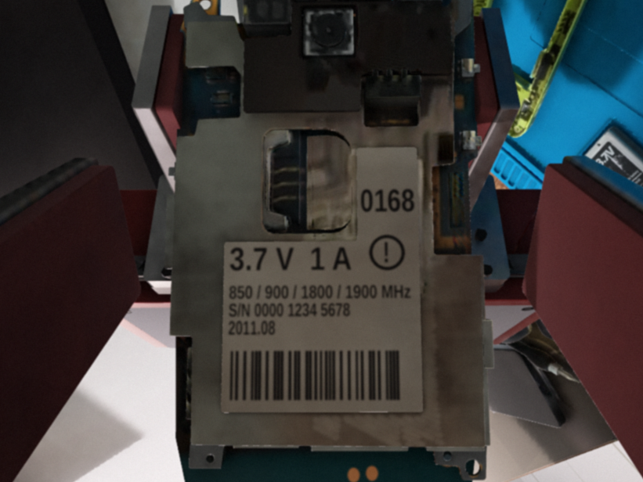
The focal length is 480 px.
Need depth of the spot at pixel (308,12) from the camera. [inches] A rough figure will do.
around 3 in
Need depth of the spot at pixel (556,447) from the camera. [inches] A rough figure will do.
around 16 in
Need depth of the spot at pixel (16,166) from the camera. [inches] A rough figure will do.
around 16 in
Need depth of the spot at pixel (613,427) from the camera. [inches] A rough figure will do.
around 2 in
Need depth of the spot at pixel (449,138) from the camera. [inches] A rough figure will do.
around 3 in
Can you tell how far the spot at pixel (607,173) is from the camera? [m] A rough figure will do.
around 0.06 m
